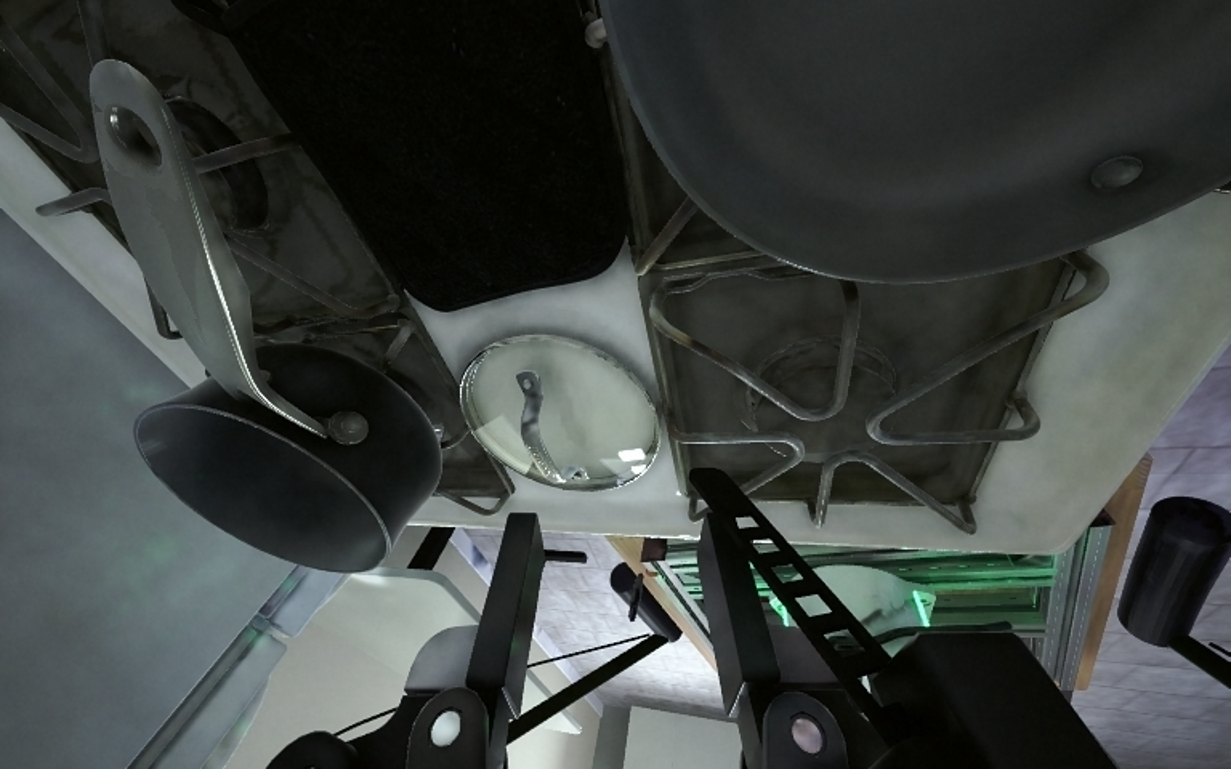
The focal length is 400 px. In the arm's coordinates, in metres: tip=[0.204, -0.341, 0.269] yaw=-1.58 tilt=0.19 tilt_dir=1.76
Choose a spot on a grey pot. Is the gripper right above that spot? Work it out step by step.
Grey pot: pixel (292, 428)
Spot straight below the gripper: (672, 273)
Offset right in the image ≈ -0.197 m
Offset up in the image ≈ -0.061 m
Image right, in the arm's axes = (cos(yaw), sin(yaw)) = (cos(-1.58), sin(-1.58)) = (-0.009, -1.000)
Image up, in the arm's axes = (-sin(yaw), cos(yaw)) = (1.000, -0.009)
Move = offset right · image right + offset up · image up = -0.197 · (-0.009, -1.000) + (-0.061) · (1.000, -0.009) = (-0.059, 0.198) m
New position = tip + move = (0.204, -0.341) + (-0.059, 0.198) = (0.145, -0.143) m
Distance to move = √((-0.059)² + 0.198²) = 0.207 m
Lined up (within 0.02 m)? 0.207 ≥ 0.02, so no
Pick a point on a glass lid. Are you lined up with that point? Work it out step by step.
Glass lid: pixel (532, 417)
Spot straight below the gripper: (672, 273)
Offset right in the image ≈ -0.088 m
Offset up in the image ≈ -0.099 m
Image right, in the arm's axes = (cos(yaw), sin(yaw)) = (cos(-1.58), sin(-1.58)) = (-0.009, -1.000)
Image up, in the arm's axes = (-sin(yaw), cos(yaw)) = (1.000, -0.009)
Move = offset right · image right + offset up · image up = -0.088 · (-0.009, -1.000) + (-0.099) · (1.000, -0.009) = (-0.098, 0.089) m
New position = tip + move = (0.204, -0.341) + (-0.098, 0.089) = (0.106, -0.252) m
Distance to move = √((-0.098)² + 0.089²) = 0.132 m
Lined up (within 0.02 m)? 0.132 ≥ 0.02, so no
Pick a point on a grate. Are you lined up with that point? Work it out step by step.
Grate: pixel (922, 386)
Spot straight below the gripper: (672, 273)
Offset right in the image ≈ 0.142 m
Offset up in the image ≈ -0.039 m
Image right, in the arm's axes = (cos(yaw), sin(yaw)) = (cos(-1.58), sin(-1.58)) = (-0.009, -1.000)
Image up, in the arm's axes = (-sin(yaw), cos(yaw)) = (1.000, -0.009)
Move = offset right · image right + offset up · image up = 0.142 · (-0.009, -1.000) + (-0.039) · (1.000, -0.009) = (-0.040, -0.142) m
New position = tip + move = (0.204, -0.341) + (-0.040, -0.142) = (0.164, -0.483) m
Distance to move = √((-0.040)² + (-0.142)²) = 0.148 m
Lined up (within 0.02 m)? 0.148 ≥ 0.02, so no
